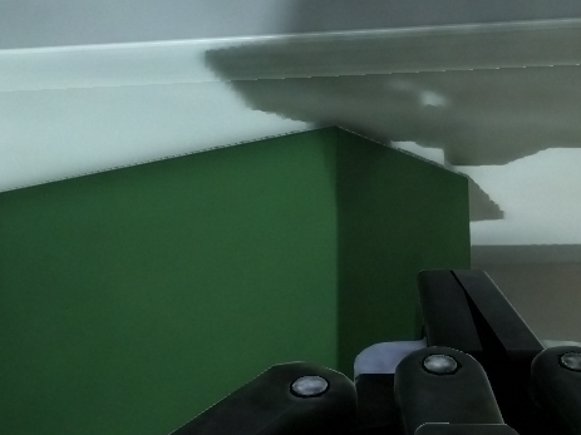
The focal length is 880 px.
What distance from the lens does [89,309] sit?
21.7cm

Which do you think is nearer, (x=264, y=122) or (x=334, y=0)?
(x=334, y=0)

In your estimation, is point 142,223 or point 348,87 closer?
point 348,87

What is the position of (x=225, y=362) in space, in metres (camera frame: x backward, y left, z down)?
(-0.188, 0.014, 0.031)

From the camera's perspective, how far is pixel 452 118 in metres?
0.176

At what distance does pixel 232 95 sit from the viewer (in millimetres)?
163

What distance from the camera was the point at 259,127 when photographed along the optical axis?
18.3 cm

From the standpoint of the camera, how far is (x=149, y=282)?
0.205 meters

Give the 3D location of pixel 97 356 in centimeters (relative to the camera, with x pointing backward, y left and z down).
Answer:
(-21.3, 4.7, 3.4)

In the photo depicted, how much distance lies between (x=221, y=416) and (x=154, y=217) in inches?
4.03

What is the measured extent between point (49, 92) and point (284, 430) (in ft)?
0.276

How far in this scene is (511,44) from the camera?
13.5 centimetres

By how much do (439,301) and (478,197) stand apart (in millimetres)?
107

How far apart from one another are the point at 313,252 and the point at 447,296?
3.4 cm

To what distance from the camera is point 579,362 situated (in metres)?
0.124

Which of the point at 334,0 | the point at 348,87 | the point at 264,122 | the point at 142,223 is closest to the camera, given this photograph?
the point at 334,0

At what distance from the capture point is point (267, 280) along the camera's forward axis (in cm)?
18.4

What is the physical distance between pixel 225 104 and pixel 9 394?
0.365 ft

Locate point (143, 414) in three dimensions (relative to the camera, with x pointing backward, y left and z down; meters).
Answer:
(-0.200, 0.033, 0.045)

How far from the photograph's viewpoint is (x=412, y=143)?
195 millimetres

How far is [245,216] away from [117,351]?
1.90 inches

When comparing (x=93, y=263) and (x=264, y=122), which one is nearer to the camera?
(x=264, y=122)

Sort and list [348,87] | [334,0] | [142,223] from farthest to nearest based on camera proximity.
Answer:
[142,223] > [348,87] > [334,0]
